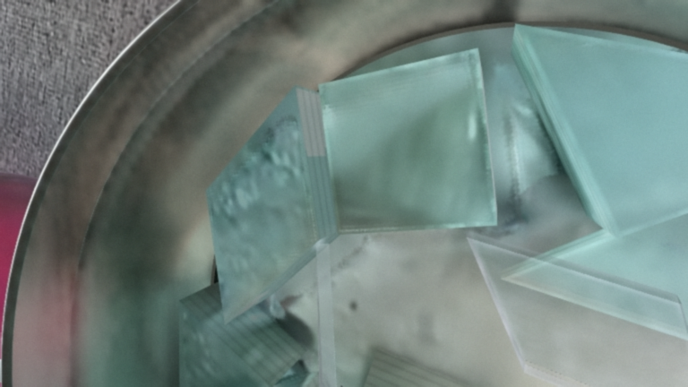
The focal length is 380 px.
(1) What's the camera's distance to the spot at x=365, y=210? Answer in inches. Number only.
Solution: 4.9
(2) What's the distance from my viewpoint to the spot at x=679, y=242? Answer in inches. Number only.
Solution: 4.5
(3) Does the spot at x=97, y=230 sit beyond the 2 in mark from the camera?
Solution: yes
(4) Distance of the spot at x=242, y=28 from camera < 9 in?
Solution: yes
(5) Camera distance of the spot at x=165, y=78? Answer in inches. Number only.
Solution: 3.8
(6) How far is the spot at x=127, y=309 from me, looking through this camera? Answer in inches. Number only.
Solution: 5.9
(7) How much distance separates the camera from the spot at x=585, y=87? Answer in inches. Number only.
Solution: 3.8
